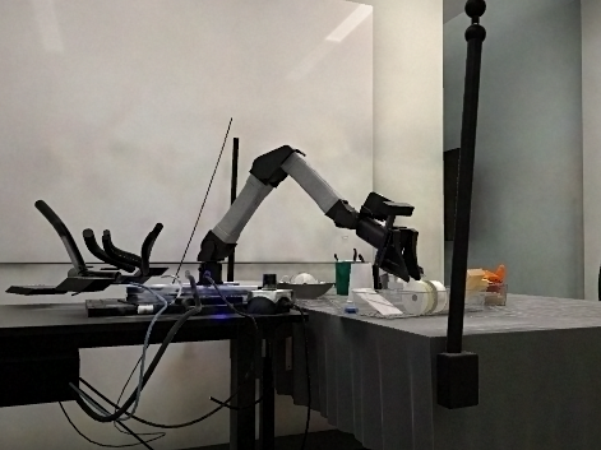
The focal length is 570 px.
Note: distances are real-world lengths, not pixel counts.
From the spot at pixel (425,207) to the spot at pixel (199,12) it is 1.33 meters.
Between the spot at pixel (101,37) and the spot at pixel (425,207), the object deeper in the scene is the spot at pixel (425,207).
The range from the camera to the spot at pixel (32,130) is 2.16 meters.
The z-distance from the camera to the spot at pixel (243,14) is 2.46 meters.
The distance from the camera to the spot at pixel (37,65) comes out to 2.18 meters.
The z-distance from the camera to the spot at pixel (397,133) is 2.70 meters.
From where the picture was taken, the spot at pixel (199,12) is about 2.39 meters away.
